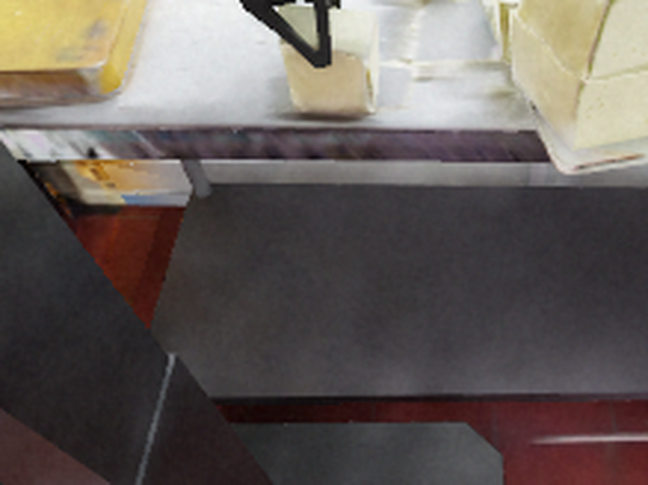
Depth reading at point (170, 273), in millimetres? 1412 millimeters
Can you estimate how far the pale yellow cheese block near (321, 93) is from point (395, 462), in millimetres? 625 millimeters
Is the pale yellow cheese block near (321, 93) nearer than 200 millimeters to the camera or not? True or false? false
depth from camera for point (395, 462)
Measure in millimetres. 960 millimeters
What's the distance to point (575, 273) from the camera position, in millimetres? 1243 millimeters
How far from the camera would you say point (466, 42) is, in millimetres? 648 millimeters
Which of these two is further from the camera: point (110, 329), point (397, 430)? point (397, 430)
